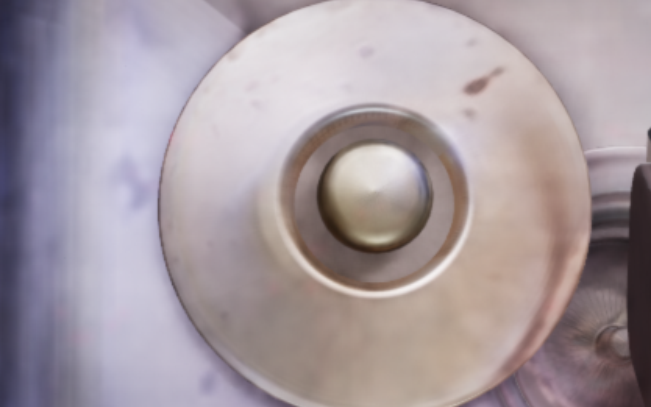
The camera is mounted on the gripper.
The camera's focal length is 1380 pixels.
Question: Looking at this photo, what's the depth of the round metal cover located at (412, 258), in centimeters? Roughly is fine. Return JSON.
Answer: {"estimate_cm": 40}

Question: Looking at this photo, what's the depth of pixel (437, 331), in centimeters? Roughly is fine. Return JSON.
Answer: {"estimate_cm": 39}

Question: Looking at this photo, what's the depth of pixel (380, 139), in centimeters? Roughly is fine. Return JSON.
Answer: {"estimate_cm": 39}

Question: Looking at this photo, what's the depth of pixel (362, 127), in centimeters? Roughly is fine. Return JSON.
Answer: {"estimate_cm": 40}

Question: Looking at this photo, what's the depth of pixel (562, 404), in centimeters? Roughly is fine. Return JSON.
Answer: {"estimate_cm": 42}

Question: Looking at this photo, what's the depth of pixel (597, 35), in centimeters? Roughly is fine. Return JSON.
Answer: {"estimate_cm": 41}

